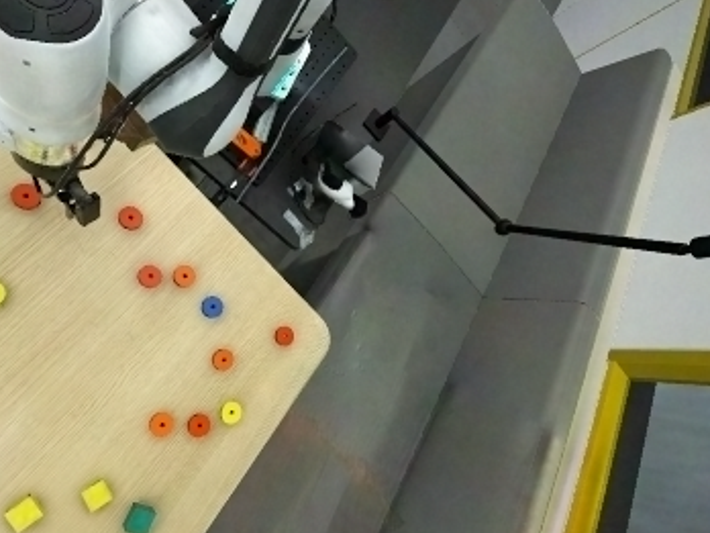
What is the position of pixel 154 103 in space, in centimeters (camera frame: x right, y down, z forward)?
(-17.7, -13.8, 32.2)

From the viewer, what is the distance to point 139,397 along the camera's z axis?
0.55 m

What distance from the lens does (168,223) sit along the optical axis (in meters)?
0.63

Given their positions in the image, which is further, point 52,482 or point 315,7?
point 315,7

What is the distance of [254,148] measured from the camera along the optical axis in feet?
2.50

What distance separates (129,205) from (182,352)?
0.830ft

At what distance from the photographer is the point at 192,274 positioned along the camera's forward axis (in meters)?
0.63

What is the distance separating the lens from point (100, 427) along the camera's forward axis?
0.51 meters

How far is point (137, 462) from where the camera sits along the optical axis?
0.53 meters

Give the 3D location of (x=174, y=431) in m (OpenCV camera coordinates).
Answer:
(-0.298, 0.264, 0.572)

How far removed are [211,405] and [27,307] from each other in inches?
12.21

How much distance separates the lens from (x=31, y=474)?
1.461ft

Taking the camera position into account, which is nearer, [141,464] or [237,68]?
[237,68]

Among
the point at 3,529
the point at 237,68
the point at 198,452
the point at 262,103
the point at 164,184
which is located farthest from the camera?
the point at 262,103

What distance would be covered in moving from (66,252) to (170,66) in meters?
0.38

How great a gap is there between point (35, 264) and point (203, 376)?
300mm

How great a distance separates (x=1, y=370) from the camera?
1.461ft
